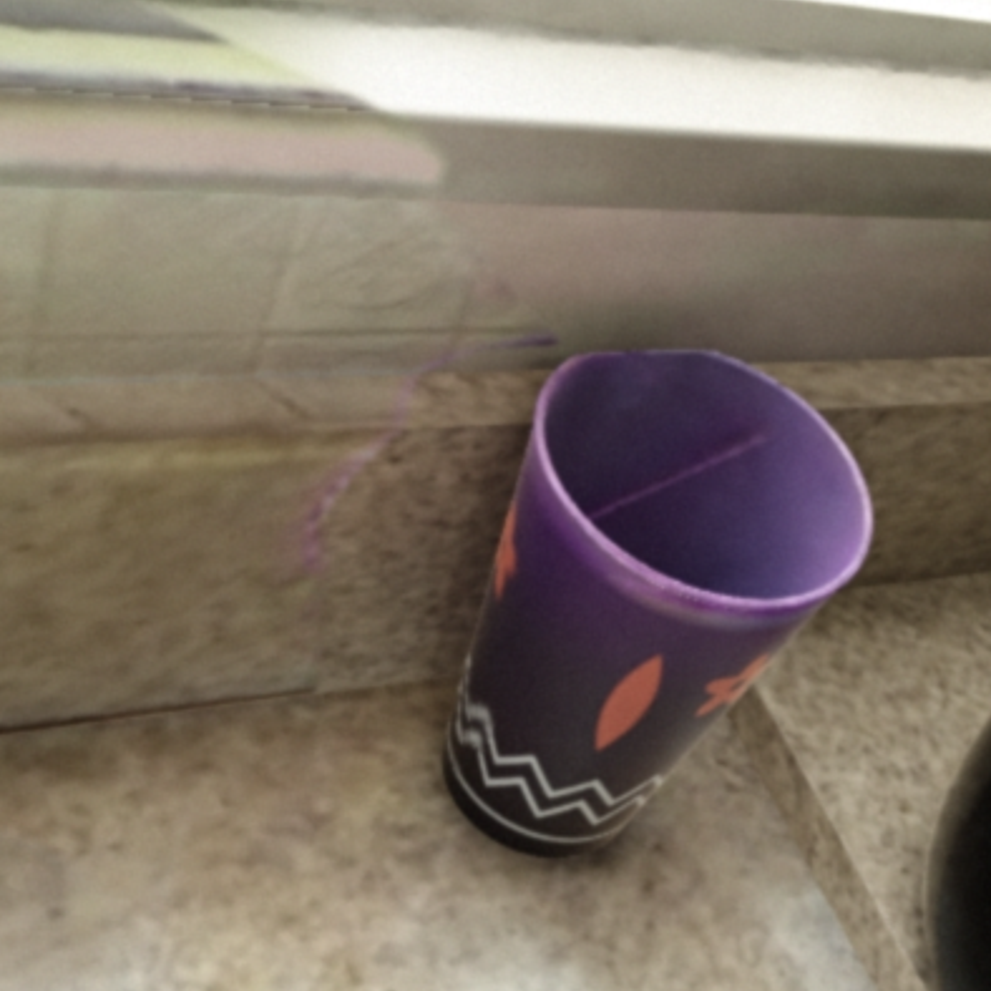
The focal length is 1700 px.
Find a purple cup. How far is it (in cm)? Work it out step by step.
Position in the image: (642, 481)
Opposite edges: (440, 761), (784, 385)
Apparent size = √((784 − 440)² + (761 − 385)²) = 510 px
Physical size ≈ 14.7 cm
Depth = focal length × physical size ÷ apparent size = 1700 × 14.7 ÷ 510 = 49.0 cm
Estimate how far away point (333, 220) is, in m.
0.39
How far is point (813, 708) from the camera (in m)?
0.55
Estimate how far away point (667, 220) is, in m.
0.44
